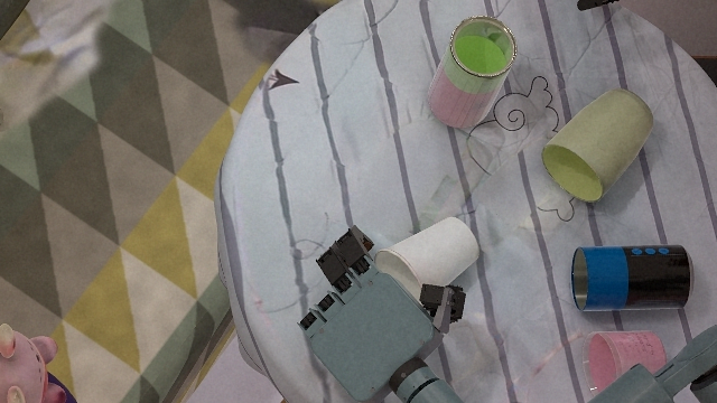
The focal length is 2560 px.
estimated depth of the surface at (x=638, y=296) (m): 2.6
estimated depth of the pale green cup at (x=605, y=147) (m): 2.7
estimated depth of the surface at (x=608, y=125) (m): 2.7
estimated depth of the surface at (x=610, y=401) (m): 2.4
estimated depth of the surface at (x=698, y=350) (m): 2.4
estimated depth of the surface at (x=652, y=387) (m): 2.4
